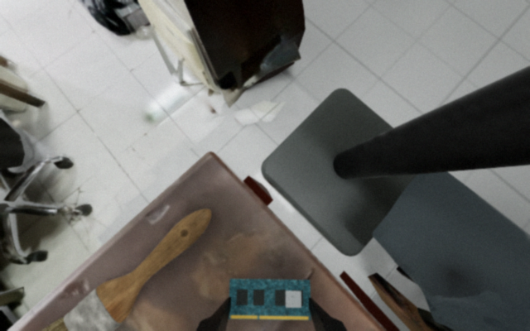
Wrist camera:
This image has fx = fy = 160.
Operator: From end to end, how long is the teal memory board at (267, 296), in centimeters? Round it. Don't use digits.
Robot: six centimetres
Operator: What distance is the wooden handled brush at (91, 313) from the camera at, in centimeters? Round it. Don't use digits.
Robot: fourteen centimetres
